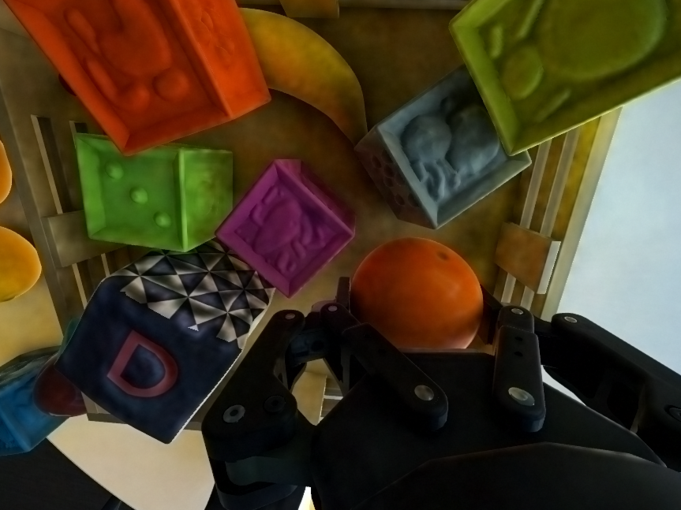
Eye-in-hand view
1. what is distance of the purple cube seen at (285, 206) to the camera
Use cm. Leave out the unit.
13.5
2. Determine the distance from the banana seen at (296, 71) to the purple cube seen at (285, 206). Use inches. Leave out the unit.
2.8
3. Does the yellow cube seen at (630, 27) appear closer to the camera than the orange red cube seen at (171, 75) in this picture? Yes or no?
yes
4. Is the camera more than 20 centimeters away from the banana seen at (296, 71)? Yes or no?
no
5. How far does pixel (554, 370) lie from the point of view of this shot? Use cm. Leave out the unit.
11.3
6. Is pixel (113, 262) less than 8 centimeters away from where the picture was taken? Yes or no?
no
